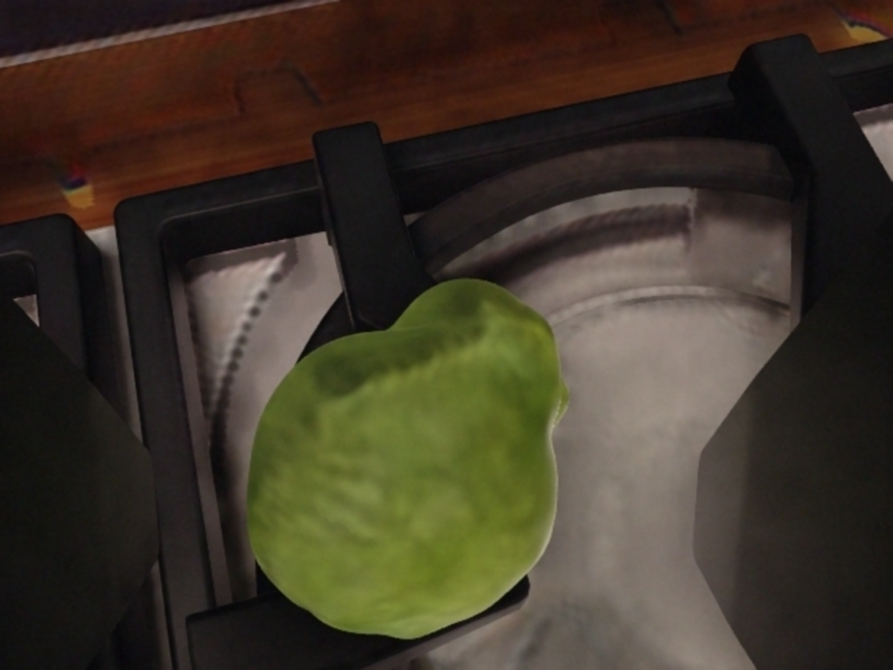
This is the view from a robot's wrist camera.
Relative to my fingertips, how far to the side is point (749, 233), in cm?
right by 4.9 cm

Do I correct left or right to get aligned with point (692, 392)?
right

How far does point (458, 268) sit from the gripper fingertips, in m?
approx. 0.053 m

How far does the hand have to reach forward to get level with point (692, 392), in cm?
approx. 3.1 cm

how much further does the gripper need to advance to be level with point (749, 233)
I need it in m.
approx. 0.054 m

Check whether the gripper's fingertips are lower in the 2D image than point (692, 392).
yes

